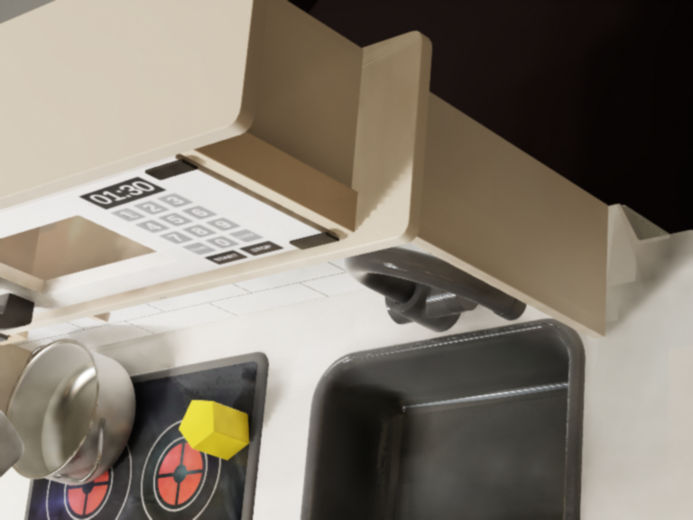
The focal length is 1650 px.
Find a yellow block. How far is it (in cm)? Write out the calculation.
Position in the image: (231, 425)
Edge pixels: (184, 417), (248, 441)
Size in pixels = sqrt((248 - 184)^2 + (441 - 417)^2) = 68 px
Physical size ≈ 5.4 cm
Distance = focal length * physical size / size in pixels = 1650 * 5.4 / 68 = 131.0 cm
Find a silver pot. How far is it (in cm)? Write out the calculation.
Position in the image: (90, 413)
Edge pixels: (37, 479), (100, 354)
Size in pixels = sqrt((100 - 37)^2 + (479 - 354)^2) = 140 px
Physical size ≈ 11.5 cm
Distance = focal length * physical size / size in pixels = 1650 * 11.5 / 140 = 135.5 cm
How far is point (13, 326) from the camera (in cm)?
103.3
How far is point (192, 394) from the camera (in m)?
1.343
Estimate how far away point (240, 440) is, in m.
1.273
